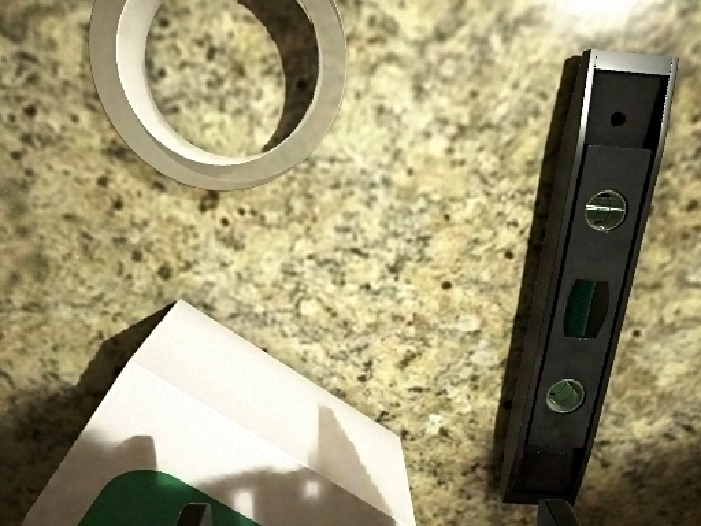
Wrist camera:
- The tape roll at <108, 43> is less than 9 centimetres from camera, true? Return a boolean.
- false
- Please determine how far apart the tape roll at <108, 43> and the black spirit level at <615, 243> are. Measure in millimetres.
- 227 millimetres
